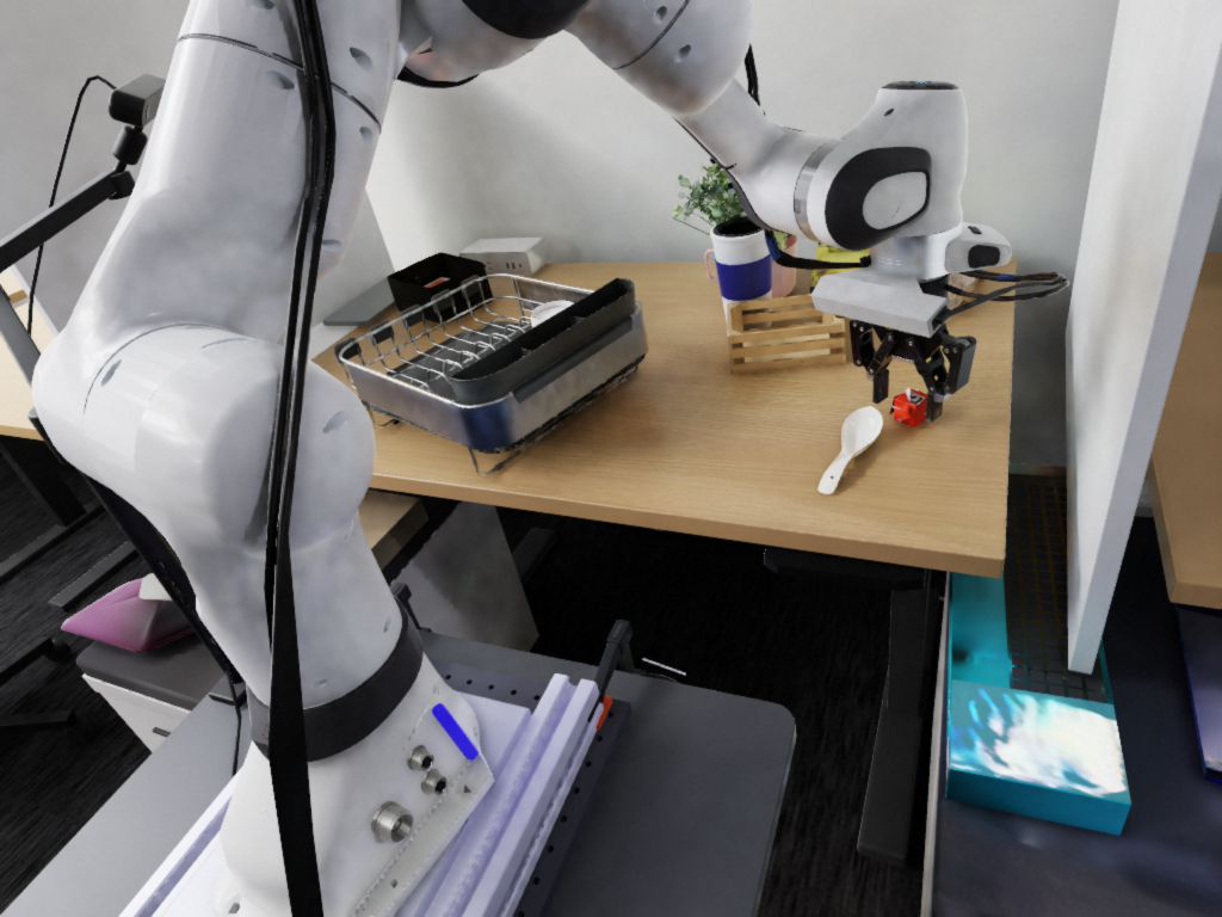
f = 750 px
Q1. Find the true width of the wooden container at 796,350.
1: 33 cm 2: 16 cm
A1. 2

Q2. Based on this photo, what's the distance between the potted plant at 722,196 and the dish rack at 427,394?
1: 212 cm 2: 54 cm 3: 107 cm 4: 27 cm
A2. 2

Q3. Give me the range from the camera to the wooden container at 796,350.
1: 104 cm 2: 155 cm
A3. 1

Q4. Which one is closer to the lens, the potted plant at 722,196 or the dark grey utensil holder at 609,308, in this image?
1: the potted plant 2: the dark grey utensil holder
A4. 2

